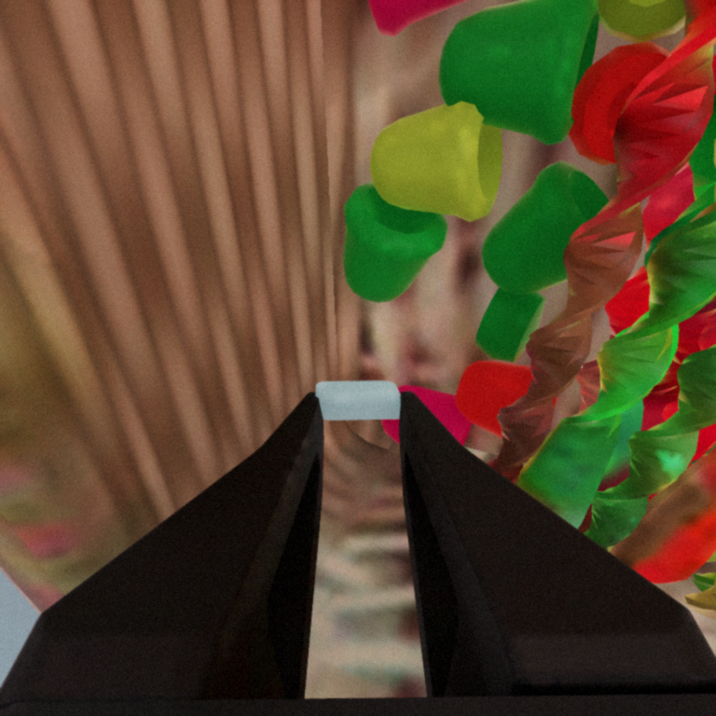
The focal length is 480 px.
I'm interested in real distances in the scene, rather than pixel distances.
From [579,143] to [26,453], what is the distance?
9.8 cm

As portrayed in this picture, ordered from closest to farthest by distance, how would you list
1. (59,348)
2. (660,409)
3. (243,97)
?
(59,348), (243,97), (660,409)

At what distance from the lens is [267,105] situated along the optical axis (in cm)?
8.4

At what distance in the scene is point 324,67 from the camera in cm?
9.4

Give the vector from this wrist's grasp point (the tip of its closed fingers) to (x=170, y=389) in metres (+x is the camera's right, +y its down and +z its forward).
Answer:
(-0.033, -0.008, -0.038)

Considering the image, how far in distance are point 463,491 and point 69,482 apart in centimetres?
5.3

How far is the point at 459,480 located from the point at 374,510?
0.248 feet

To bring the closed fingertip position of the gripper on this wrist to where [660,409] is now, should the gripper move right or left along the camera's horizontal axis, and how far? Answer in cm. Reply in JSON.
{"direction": "right", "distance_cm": 6.5}

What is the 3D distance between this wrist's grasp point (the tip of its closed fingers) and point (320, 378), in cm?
1.8

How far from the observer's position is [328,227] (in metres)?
0.113

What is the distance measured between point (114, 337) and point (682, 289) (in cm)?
8.5

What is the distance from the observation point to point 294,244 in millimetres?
103

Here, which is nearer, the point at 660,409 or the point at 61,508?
the point at 61,508

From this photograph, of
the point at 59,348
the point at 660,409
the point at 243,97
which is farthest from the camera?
the point at 660,409

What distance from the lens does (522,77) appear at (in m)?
0.074

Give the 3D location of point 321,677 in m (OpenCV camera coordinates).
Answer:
(-0.009, 0.076, 0.112)

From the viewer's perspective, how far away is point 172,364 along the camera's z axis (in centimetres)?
8.1

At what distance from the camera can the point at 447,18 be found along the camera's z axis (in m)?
0.088

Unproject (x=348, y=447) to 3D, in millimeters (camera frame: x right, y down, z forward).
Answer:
(-3, 28, 150)

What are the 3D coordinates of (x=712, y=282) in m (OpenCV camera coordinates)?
(0.052, -0.011, 0.069)

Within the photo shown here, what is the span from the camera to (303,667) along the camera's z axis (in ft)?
0.295

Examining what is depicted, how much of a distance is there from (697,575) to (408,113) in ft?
0.399

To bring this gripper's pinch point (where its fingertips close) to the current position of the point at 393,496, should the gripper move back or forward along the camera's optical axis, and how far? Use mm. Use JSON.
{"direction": "forward", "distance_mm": 23}

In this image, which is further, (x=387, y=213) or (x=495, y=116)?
(x=387, y=213)

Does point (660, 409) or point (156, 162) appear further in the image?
point (660, 409)

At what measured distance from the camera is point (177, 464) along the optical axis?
89 mm

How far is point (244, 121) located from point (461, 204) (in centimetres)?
4.1
